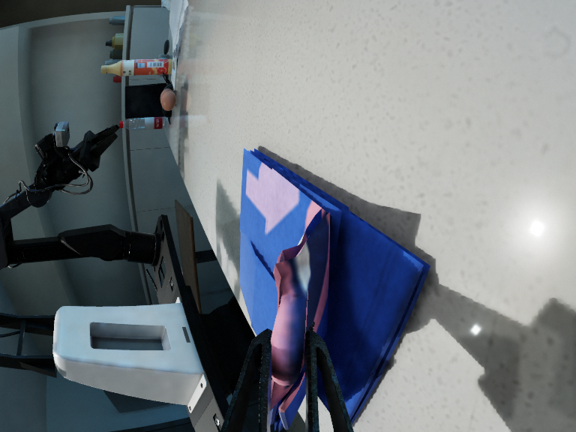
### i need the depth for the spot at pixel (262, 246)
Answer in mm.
247

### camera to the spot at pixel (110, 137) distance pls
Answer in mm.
528

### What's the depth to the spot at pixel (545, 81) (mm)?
65

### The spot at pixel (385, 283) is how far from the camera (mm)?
138

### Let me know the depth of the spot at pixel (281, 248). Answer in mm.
212

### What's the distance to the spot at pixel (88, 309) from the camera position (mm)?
389

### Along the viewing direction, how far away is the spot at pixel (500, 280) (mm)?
92

